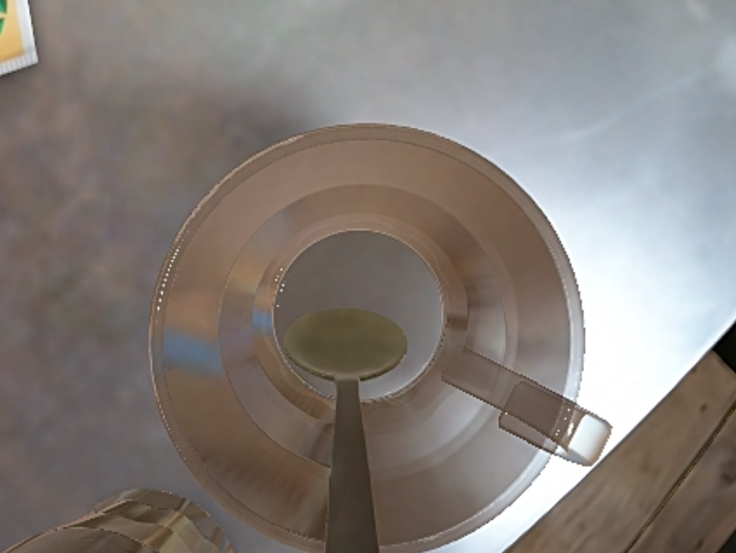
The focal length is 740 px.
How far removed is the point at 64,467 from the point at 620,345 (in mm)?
201

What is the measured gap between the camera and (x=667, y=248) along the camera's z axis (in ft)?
0.815

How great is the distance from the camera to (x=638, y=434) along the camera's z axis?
1.981 ft

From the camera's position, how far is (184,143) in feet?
0.798

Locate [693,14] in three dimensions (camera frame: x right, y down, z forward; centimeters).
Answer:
(12.3, -9.8, 24.8)

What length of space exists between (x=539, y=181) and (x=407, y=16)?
72mm

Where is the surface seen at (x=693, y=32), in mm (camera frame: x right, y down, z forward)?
(122, -91, 248)

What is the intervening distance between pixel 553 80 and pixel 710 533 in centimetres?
53.4

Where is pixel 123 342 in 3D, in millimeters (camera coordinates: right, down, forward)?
(-83, 22, 243)

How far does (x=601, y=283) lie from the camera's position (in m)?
0.248

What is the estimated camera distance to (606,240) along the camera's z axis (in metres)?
0.248

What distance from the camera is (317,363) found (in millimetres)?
191

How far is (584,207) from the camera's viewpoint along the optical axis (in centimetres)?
24.7

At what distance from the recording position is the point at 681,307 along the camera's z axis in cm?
24.9

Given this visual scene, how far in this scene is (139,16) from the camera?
24.2cm
